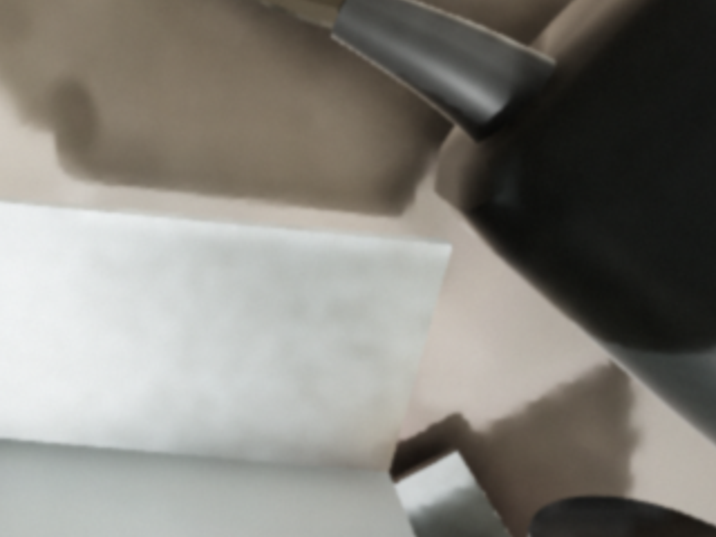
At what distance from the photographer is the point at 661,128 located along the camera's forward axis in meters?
0.127

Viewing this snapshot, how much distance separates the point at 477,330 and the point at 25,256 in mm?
111

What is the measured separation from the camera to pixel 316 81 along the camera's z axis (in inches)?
6.53

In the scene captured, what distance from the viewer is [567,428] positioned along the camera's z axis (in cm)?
20.7

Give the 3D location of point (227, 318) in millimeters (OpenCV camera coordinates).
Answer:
(-20, 8, 121)

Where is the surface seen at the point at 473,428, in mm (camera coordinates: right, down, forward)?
(25, 37, 202)

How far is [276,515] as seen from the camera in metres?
0.121

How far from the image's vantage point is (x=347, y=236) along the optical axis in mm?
120

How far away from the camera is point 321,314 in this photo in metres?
0.124

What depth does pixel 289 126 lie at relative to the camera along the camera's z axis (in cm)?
16.8

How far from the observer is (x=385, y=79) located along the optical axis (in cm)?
16.9

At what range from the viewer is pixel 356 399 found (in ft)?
0.432

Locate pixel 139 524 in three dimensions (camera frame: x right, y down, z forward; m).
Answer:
(-0.031, 0.036, 0.112)
